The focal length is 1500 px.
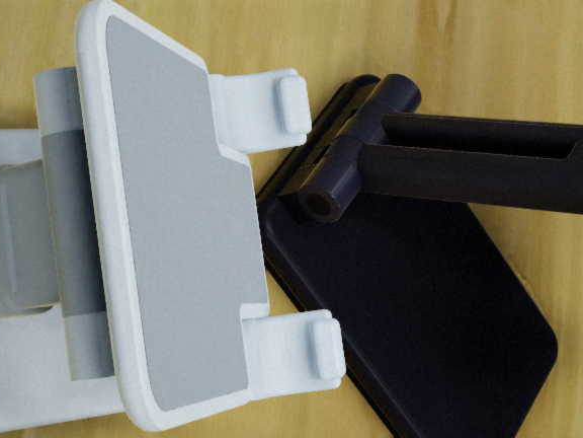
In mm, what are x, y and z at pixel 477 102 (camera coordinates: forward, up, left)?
(462, 36, -57)

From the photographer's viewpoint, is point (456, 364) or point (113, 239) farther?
point (456, 364)

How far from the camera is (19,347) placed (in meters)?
0.326

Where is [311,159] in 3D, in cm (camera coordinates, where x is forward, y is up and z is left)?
(39.2, 1.5, -0.5)

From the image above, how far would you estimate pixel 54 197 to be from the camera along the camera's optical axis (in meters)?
0.225

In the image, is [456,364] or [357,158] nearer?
[357,158]

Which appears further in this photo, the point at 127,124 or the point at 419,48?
the point at 419,48

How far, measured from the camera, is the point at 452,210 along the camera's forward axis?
431mm

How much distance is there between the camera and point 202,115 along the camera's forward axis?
26.9 centimetres

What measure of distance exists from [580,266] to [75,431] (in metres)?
0.205

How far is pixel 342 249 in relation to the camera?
1.306 feet

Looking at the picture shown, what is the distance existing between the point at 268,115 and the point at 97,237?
0.086 meters

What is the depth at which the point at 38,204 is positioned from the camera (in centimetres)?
22.9

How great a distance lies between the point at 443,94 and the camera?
0.451 meters

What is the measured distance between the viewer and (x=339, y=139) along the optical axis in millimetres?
386

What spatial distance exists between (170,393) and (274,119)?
9.4 centimetres

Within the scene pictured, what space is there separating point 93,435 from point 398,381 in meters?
0.095
